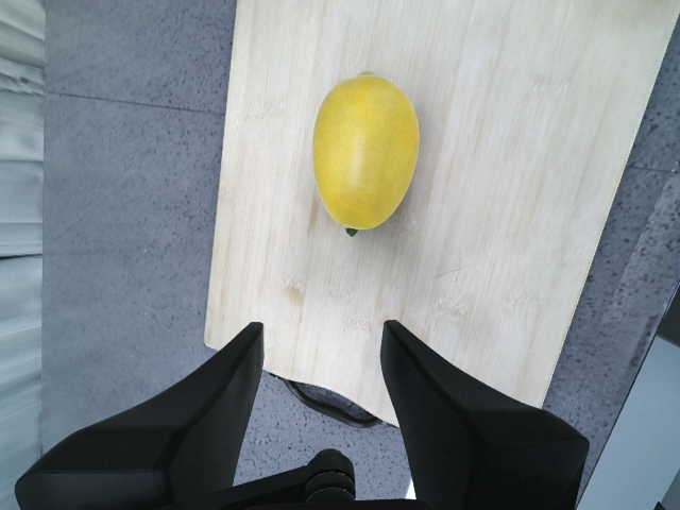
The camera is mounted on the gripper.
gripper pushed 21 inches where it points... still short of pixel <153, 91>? no
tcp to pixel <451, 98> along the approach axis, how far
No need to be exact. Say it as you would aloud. three inches
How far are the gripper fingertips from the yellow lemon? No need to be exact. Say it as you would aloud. four inches
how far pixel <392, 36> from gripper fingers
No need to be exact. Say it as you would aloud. eight inches
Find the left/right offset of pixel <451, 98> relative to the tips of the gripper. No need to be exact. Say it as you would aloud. right: three inches
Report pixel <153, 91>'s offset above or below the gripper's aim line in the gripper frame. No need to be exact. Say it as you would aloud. up: six inches
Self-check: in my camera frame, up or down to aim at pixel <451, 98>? up
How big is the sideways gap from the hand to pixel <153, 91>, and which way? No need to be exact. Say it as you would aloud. left: seven inches
